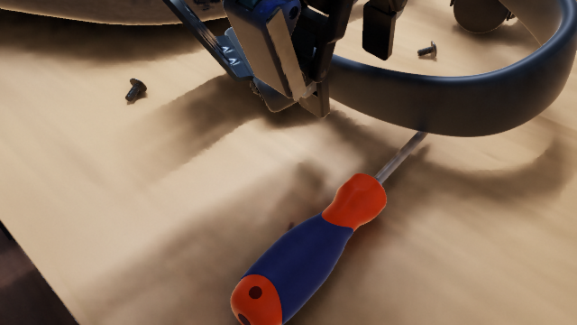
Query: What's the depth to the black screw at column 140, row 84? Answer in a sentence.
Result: The picture puts the black screw at column 140, row 84 at a depth of 34.5 cm.
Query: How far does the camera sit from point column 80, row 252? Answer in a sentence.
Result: The distance between the lens and point column 80, row 252 is 23.7 cm.
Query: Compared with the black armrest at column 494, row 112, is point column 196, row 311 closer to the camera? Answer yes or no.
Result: Yes
